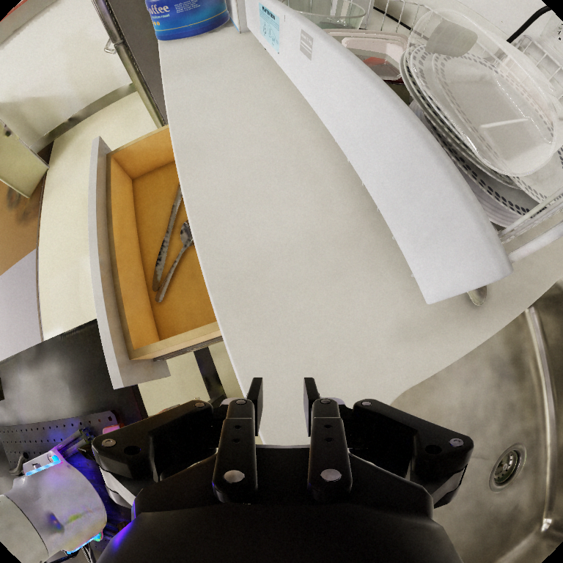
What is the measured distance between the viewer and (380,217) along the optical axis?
0.875 ft

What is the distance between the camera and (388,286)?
0.249 meters

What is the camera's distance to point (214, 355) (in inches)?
41.49

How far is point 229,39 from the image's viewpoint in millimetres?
371

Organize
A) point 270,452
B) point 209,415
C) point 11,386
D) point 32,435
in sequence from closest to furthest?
1. point 270,452
2. point 209,415
3. point 32,435
4. point 11,386

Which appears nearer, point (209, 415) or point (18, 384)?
point (209, 415)

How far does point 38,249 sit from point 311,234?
74.06 inches

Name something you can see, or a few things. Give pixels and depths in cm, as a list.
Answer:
- table knife (166, 243): 43.8 cm
- spoon (189, 240): 44.0 cm
- dish drainer (400, 173): 17.6 cm
- clear plastic container (522, 115): 20.5 cm
- drawer (117, 195): 39.5 cm

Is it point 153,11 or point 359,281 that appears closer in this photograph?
point 359,281

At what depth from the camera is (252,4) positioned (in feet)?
0.853

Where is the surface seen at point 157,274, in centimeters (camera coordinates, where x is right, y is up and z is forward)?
(-21.6, 1.2, 42.6)

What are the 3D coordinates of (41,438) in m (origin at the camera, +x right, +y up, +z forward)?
(-0.467, -0.304, 0.294)

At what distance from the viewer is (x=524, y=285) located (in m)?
0.245

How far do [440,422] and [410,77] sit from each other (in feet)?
1.653

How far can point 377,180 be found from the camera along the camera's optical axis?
210 millimetres

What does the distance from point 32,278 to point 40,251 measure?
7.22 inches

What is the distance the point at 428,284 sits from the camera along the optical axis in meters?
0.196

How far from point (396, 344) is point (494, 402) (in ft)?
1.116
